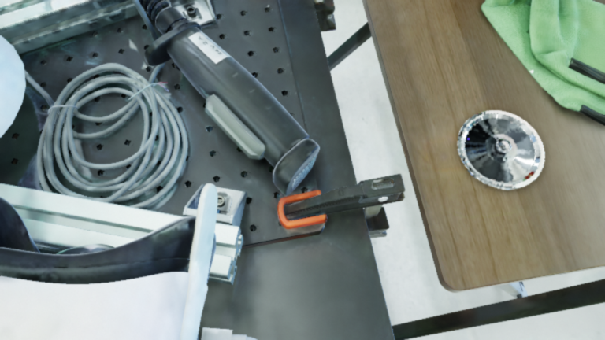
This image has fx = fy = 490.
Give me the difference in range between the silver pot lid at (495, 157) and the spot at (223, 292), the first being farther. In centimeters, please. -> The silver pot lid at (495, 157) is farther by 13.1 cm.
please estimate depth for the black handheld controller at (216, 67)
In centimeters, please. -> It's about 42.2 cm away.
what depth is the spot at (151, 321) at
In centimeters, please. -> 24.9 cm, roughly.
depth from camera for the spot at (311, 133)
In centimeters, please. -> Roughly 47.0 cm from the viewpoint.
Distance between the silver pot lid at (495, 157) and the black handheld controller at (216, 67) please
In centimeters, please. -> Looks like 32.2 cm.
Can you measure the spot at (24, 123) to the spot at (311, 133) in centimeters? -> 26.6 cm or so.
